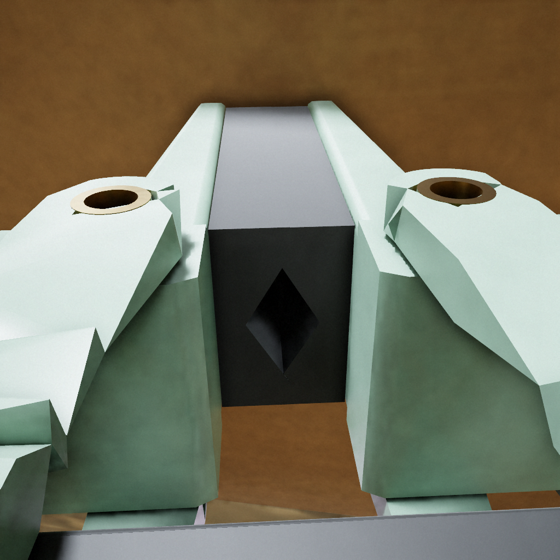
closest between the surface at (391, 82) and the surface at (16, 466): surface at (16, 466)
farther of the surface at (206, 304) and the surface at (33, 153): surface at (33, 153)
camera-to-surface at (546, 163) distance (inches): 3.9
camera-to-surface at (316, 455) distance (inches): 7.2
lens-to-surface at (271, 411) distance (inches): 6.6
